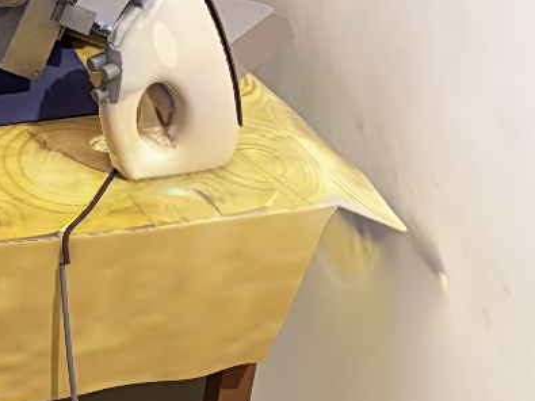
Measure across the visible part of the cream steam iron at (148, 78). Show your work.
Real size ≈ 14.8 cm
Endpoints: (92, 96), (231, 54)
Apparent size = √((231 − 92)² + (96 − 54)²) = 145 px
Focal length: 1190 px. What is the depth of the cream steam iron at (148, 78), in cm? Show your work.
Distance from the camera = focal length × real size / apparent size = 1190 × 14.8 / 145 = 121.5 cm
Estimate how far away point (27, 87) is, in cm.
135.7
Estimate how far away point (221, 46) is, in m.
1.210
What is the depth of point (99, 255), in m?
1.183
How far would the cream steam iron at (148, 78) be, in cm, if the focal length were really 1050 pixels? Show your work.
Distance from the camera = focal length × real size / apparent size = 1050 × 14.8 / 145 = 107.2 cm
